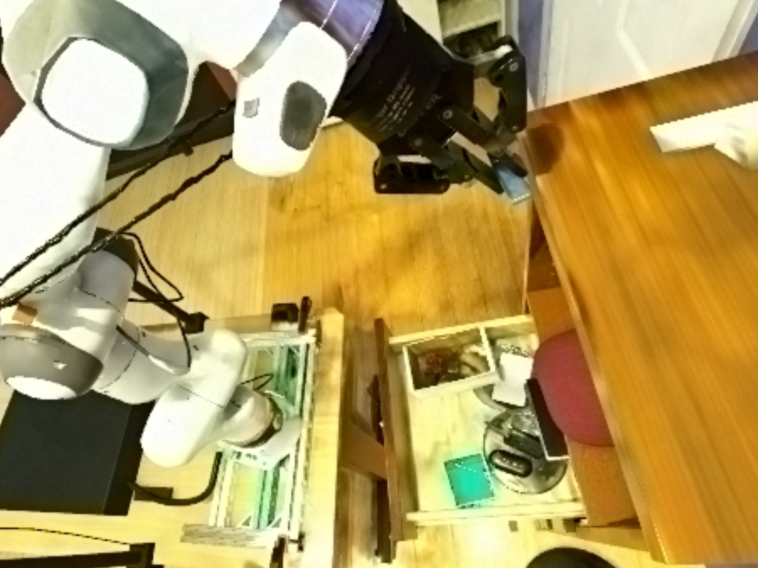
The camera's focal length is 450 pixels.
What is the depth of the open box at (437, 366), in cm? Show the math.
Physical size ≈ 14.6 cm
Endpoints: (408, 374), (493, 353)
Size in the image = √((493 − 408)² + (374 − 353)²) = 88 px
Depth = focal length × physical size / size in the image = 450 × 14.6 / 88 = 74.7 cm
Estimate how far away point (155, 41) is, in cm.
21.4
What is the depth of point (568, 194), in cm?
37.8
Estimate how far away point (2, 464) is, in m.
1.252
